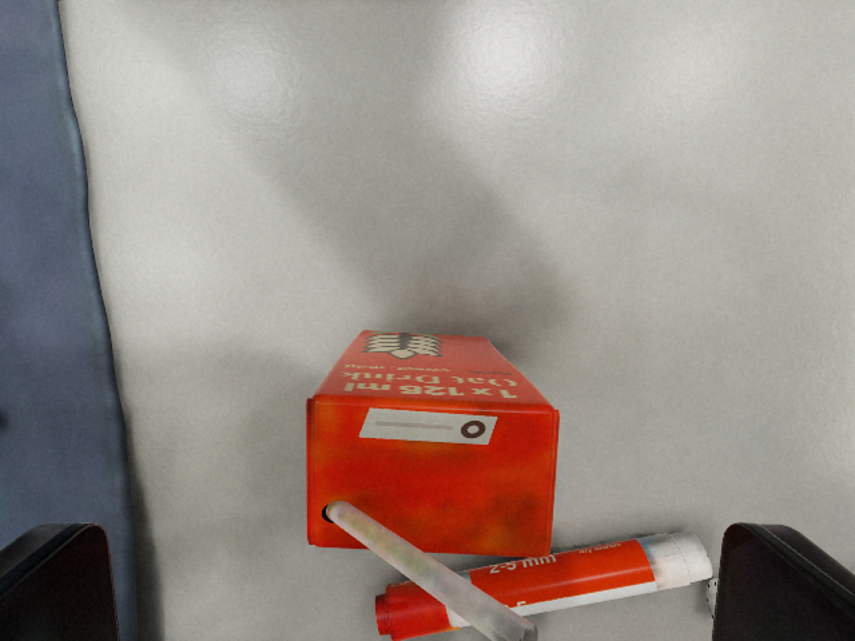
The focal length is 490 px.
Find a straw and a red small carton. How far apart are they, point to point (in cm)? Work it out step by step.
Straw: pixel (436, 584), depth: about 7.1 cm
Red small carton: pixel (461, 430), depth: about 9.3 cm
Offset in the image plane: about 1.8 cm
Depth offset = 9.3 - 7.1 = 2.2 cm
Straight-line distance = sqrt(offset in the image plane^2 + depth offset^2) = sqrt(1.8^2 + 2.2^2) = 2.8 cm
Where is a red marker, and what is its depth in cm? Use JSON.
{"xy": [688, 560], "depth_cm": 17.3}
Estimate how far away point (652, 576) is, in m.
0.172
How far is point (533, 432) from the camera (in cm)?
9.3
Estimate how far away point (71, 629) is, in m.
0.052
